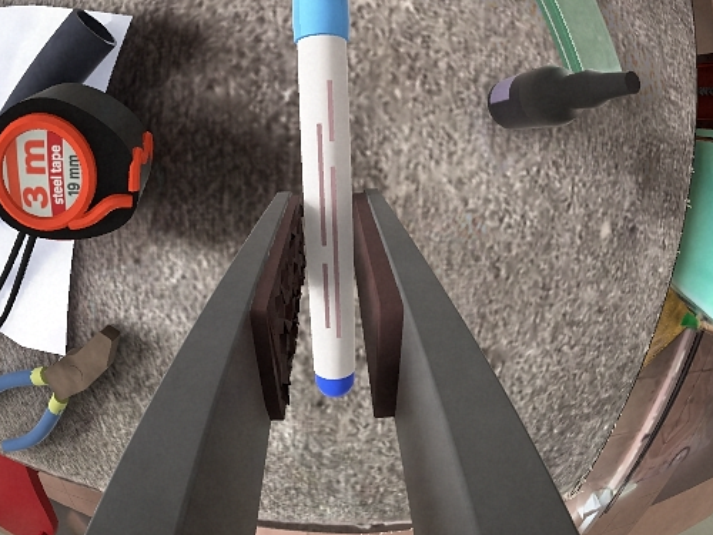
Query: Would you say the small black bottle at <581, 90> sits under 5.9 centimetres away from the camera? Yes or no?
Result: No
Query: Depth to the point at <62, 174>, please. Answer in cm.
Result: 11.6 centimetres
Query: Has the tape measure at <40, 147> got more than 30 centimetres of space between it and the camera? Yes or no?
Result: No
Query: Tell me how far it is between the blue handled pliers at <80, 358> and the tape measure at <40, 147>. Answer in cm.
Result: 13.2 centimetres
